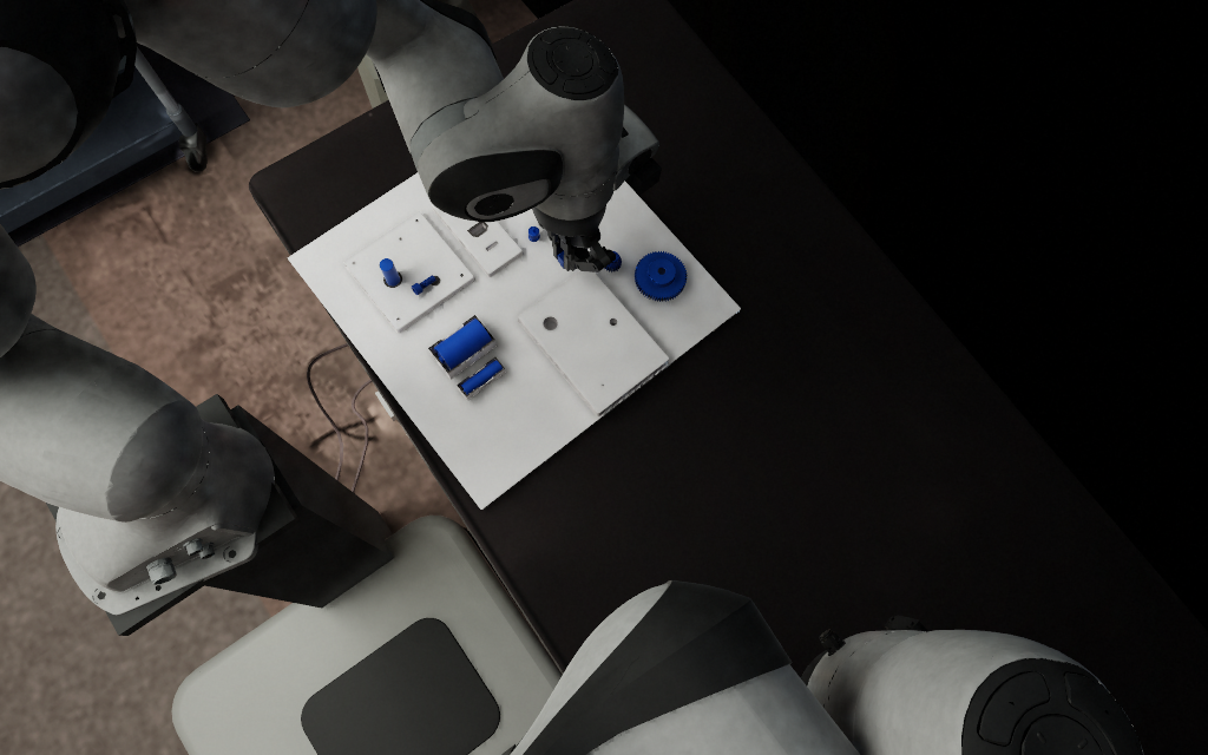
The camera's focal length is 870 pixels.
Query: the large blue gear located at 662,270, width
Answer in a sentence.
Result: To fit around the large blue gear located at 662,270, the fingers should spread 6.1 centimetres.
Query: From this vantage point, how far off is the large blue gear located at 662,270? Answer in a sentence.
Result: The large blue gear located at 662,270 has a depth from the camera of 103.2 centimetres.
